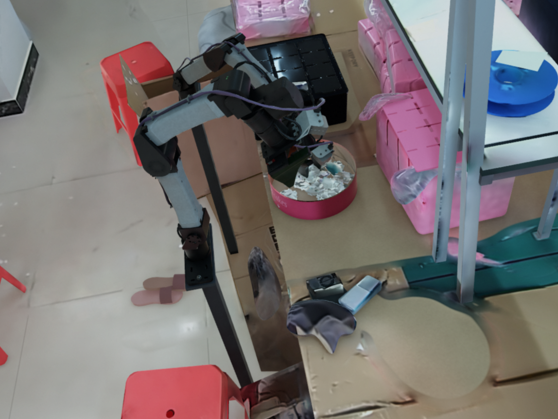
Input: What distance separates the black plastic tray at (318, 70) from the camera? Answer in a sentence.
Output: The image puts the black plastic tray at (318, 70) at a depth of 2.04 metres.
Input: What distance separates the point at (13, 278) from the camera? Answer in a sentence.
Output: The image puts the point at (13, 278) at a depth of 2.62 metres.
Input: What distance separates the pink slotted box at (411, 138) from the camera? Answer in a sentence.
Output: The image puts the pink slotted box at (411, 138) at a depth of 1.57 metres.
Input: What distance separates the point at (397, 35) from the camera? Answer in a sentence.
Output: The image puts the point at (397, 35) at a depth of 1.91 metres.
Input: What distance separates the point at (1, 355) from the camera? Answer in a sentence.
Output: The image puts the point at (1, 355) at a depth of 2.42 metres.
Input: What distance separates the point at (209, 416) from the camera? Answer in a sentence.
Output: The image puts the point at (209, 416) at a depth of 1.63 metres.
